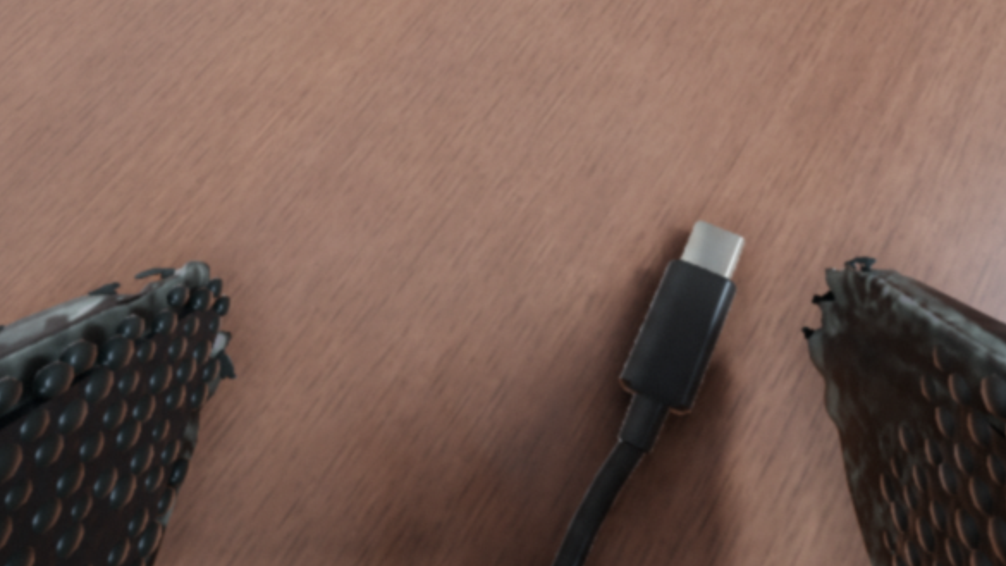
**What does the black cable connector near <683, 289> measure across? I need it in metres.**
0.011 m.

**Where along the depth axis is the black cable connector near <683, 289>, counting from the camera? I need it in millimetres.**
100 mm.

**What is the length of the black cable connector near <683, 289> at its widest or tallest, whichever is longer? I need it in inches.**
1.4 in.

